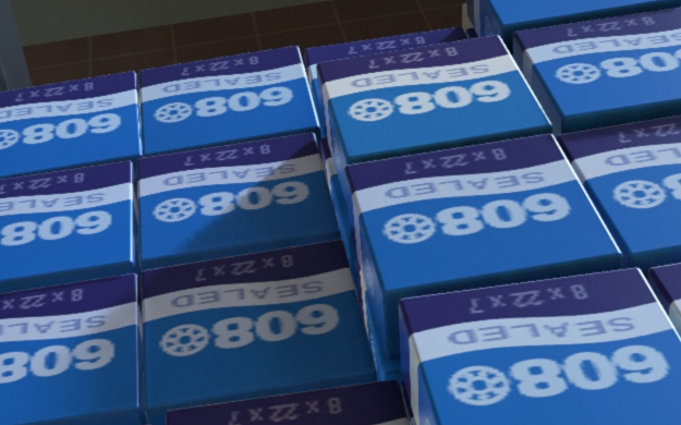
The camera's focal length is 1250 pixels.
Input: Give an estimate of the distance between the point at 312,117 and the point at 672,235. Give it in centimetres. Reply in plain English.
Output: approx 8.8 centimetres
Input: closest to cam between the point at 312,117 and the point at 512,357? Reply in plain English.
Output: The point at 512,357 is closer to the camera.
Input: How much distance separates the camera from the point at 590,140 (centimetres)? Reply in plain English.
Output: Depth: 20.9 centimetres.
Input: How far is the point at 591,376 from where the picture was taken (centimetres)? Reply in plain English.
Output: The camera is 16.2 centimetres from the point at 591,376.
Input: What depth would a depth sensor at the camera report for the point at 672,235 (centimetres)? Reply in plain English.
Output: I'd say 18.6 centimetres.
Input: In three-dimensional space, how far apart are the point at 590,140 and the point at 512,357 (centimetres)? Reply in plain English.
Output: I'd say 5.7 centimetres.
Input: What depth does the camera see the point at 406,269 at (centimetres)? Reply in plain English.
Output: That's 18.4 centimetres.
